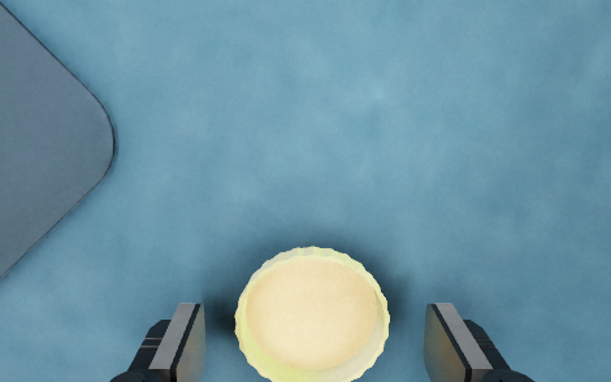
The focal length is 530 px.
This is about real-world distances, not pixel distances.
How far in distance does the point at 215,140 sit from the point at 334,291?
61 mm

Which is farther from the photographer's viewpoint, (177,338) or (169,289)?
(169,289)

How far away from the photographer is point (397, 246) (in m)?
0.170

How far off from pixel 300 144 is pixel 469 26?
0.195ft

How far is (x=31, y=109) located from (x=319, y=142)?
0.085 m

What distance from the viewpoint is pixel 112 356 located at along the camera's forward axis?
0.179 metres

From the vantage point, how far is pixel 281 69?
155mm

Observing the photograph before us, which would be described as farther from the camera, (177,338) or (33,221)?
(33,221)

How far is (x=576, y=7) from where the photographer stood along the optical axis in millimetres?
152

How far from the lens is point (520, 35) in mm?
154

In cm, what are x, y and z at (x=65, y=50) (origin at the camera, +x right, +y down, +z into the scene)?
(-7.0, -4.1, 15.3)

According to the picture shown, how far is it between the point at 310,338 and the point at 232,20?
0.337 feet

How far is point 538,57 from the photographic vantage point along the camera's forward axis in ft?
0.511

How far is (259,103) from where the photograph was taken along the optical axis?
15.8 cm

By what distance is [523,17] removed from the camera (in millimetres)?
153

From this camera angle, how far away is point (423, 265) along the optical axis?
0.172m

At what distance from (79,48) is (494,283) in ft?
0.484

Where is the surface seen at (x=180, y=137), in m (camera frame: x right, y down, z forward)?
(-0.038, -0.016, 0.160)

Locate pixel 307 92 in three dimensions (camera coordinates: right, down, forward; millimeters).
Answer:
(1, -29, 157)

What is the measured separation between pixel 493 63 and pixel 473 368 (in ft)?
0.282
